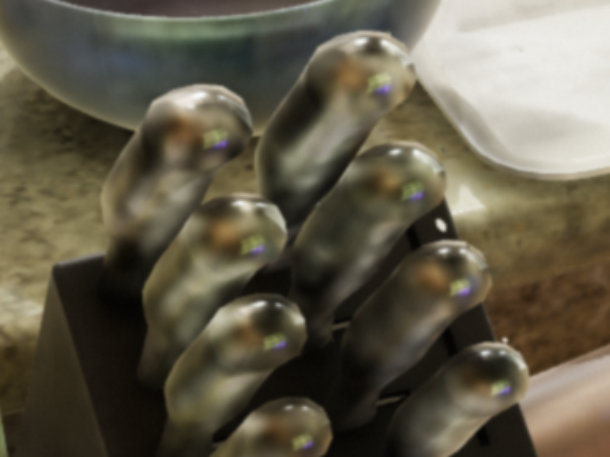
Estimate the extra distance from the camera to pixel (x=481, y=31) compared with the knife @ (x=244, y=354).
a: 44 cm b: 14 cm c: 25 cm d: 80 cm
a
How far off is pixel (x=552, y=102) from whoever took this picture?
a: 52 cm b: 104 cm
b
Depth reading at pixel (x=23, y=128)?
a: 62 cm b: 104 cm
b
